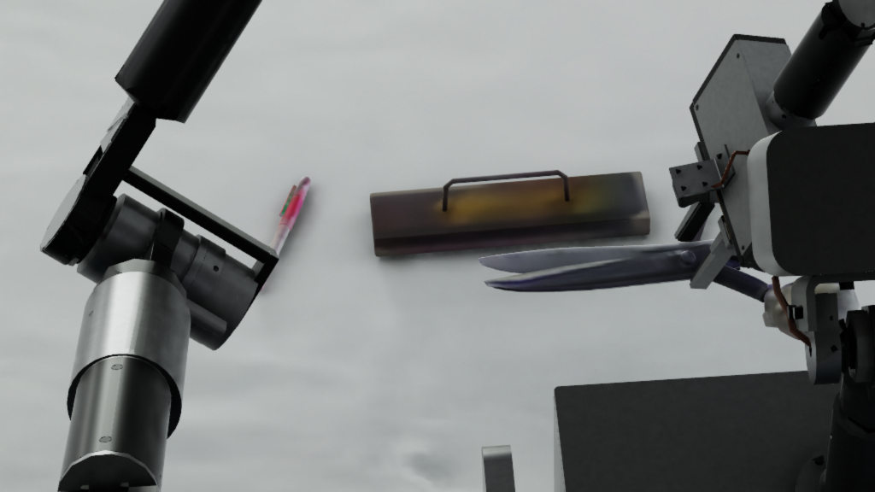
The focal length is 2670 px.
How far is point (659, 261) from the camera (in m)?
2.027
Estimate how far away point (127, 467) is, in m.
1.429
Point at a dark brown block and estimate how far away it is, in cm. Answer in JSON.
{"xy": [541, 209], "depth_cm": 220.7}
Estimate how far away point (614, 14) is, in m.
2.414
